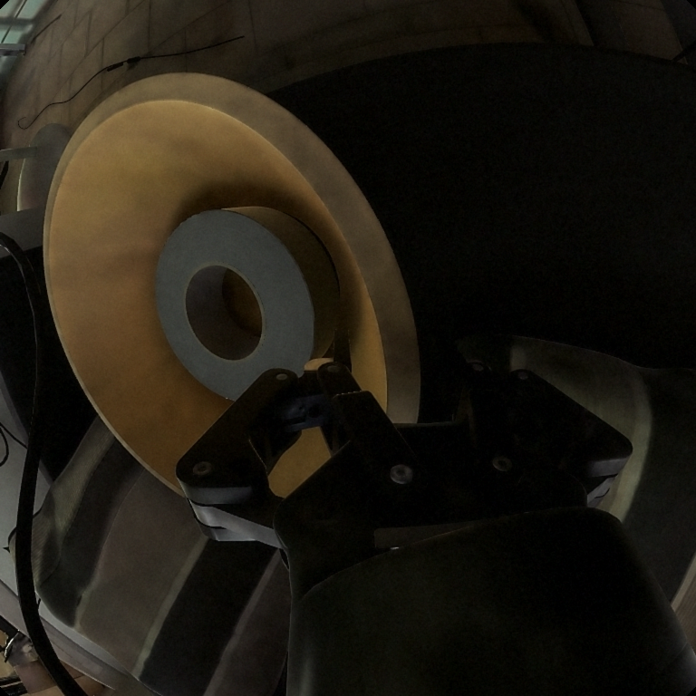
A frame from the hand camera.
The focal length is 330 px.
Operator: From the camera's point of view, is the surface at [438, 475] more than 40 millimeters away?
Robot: yes
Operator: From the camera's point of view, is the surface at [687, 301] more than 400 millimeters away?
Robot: no
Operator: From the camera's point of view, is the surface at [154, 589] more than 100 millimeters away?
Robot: yes
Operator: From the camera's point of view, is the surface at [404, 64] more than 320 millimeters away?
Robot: no
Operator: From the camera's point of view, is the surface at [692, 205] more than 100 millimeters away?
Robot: yes
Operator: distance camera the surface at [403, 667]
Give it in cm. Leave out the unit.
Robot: 2.5
